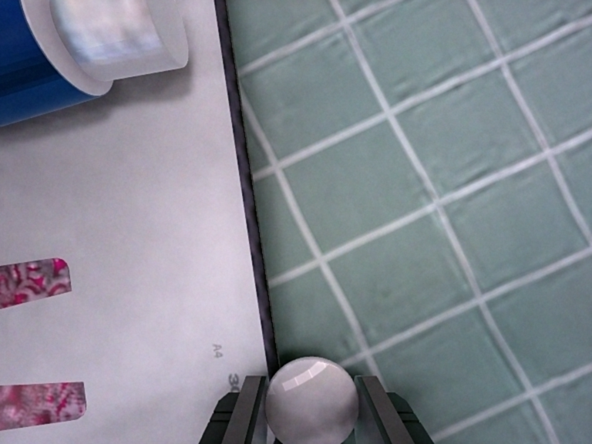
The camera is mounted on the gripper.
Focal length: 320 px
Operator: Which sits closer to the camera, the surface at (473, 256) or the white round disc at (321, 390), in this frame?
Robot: The white round disc at (321, 390) is the nearer one.
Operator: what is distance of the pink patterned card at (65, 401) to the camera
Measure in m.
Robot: It's roughly 0.112 m from the lens.
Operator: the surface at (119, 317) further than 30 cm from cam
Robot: No.
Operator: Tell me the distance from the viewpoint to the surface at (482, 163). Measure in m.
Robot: Approximately 0.119 m.
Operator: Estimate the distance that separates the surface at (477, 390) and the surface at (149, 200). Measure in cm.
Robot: That's roughly 13.7 cm.
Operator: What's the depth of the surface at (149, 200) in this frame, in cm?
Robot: The depth is 11.3 cm.
